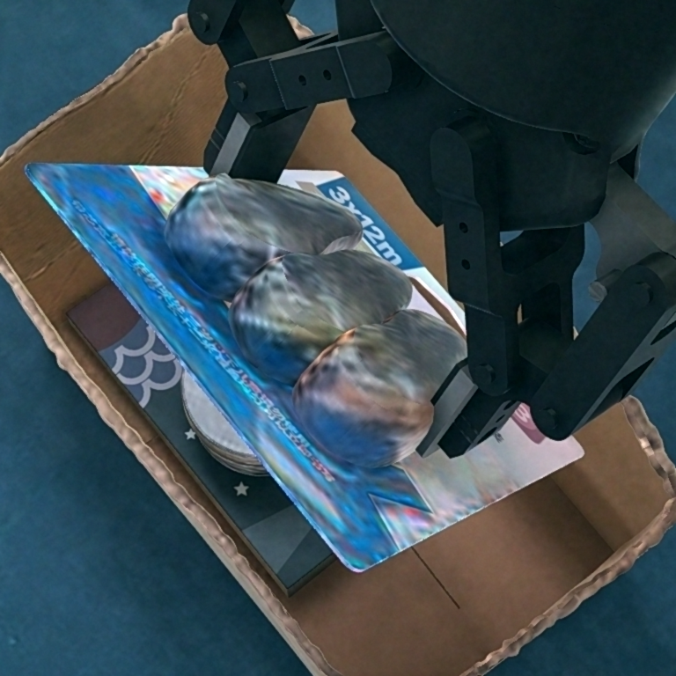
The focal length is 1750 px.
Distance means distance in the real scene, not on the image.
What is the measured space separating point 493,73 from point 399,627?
39.9cm

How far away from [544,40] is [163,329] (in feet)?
0.409

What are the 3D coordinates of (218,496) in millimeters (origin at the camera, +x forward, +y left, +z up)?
(693, 47, -63)

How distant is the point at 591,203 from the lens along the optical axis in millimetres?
363

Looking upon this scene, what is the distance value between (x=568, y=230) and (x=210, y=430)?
28.9 centimetres

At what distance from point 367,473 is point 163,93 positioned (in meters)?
0.254

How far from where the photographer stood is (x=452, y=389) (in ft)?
1.364

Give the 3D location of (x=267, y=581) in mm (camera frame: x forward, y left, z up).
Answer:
(701, 28, -97)

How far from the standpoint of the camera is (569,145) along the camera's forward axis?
1.171 feet

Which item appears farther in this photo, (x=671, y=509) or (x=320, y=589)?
(x=320, y=589)

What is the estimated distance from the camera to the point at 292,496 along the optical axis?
39.0 cm

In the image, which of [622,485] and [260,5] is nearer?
[260,5]

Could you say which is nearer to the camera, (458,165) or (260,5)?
(458,165)

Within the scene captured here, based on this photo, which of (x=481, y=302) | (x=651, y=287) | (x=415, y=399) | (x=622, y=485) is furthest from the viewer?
(x=622, y=485)

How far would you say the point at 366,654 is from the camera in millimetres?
692

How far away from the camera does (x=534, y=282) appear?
0.395 m

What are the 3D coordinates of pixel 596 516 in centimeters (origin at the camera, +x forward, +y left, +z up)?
(69.0, -10.2, -7.0)

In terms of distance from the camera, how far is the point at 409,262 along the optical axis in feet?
1.810

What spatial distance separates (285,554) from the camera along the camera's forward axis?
0.686 metres

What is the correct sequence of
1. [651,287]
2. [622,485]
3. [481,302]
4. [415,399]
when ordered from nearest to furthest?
[651,287]
[481,302]
[415,399]
[622,485]

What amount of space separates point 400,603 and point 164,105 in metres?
0.218

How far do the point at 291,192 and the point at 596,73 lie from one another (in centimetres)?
15.3

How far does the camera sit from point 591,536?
0.706 meters
